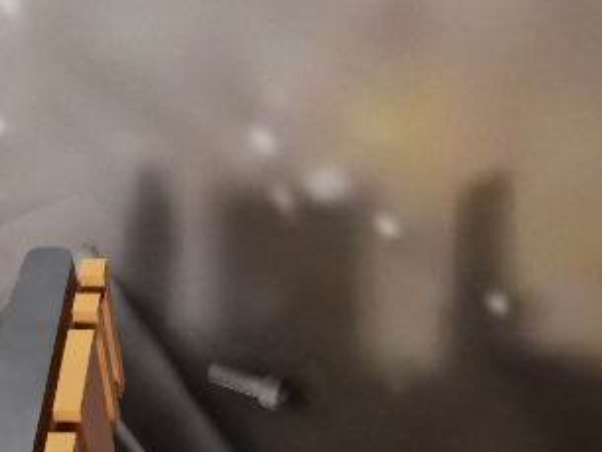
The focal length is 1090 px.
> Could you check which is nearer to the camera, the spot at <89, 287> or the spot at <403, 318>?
the spot at <89, 287>
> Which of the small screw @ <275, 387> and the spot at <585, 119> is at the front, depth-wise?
the spot at <585, 119>
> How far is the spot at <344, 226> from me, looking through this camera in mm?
187 millimetres
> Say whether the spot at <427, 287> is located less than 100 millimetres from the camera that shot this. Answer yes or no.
no
